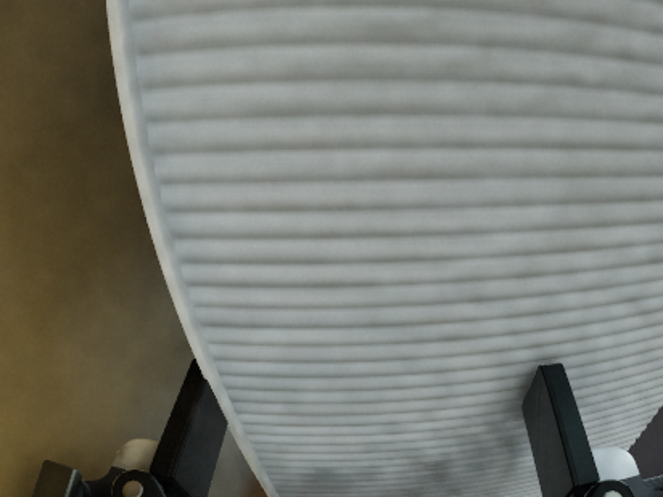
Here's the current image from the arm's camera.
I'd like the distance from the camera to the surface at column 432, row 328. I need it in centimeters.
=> roughly 10.0 centimeters
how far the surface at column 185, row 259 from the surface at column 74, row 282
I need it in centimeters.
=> roughly 4.5 centimeters
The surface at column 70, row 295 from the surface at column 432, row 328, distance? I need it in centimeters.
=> roughly 9.7 centimeters
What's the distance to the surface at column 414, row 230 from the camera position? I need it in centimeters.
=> roughly 8.4 centimeters
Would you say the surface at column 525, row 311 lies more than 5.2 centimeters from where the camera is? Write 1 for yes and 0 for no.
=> 1
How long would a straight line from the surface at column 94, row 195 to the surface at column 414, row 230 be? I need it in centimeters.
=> roughly 9.1 centimeters
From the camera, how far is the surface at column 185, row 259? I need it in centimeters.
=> roughly 9.1 centimeters
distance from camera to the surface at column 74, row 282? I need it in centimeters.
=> roughly 10.8 centimeters
